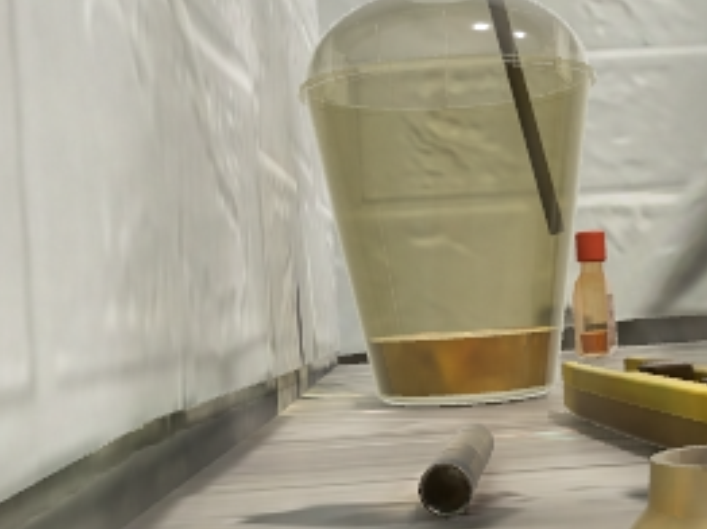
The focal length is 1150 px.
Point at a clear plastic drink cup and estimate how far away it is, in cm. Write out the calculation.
Pixel: (478, 152)
Opposite edges: (446, 53), (446, 404)
Apparent size = 404 − 53 = 351 px
Actual size ≈ 10.4 cm
Depth = focal length × actual size ÷ apparent size = 1150 × 10.4 ÷ 351 = 34.1 cm
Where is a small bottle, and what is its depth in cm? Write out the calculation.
Pixel: (592, 327)
Opposite edges: (591, 261), (596, 356)
Apparent size = √((596 − 591)² + (356 − 261)²) = 95 px
Actual size ≈ 4.6 cm
Depth = focal length × actual size ÷ apparent size = 1150 × 4.6 ÷ 95 = 55.7 cm
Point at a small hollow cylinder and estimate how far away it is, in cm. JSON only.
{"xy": [435, 492], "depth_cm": 18.8}
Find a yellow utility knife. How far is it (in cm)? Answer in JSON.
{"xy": [662, 419], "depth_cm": 22.9}
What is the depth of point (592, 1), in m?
0.609
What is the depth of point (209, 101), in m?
0.269
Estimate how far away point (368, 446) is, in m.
0.271
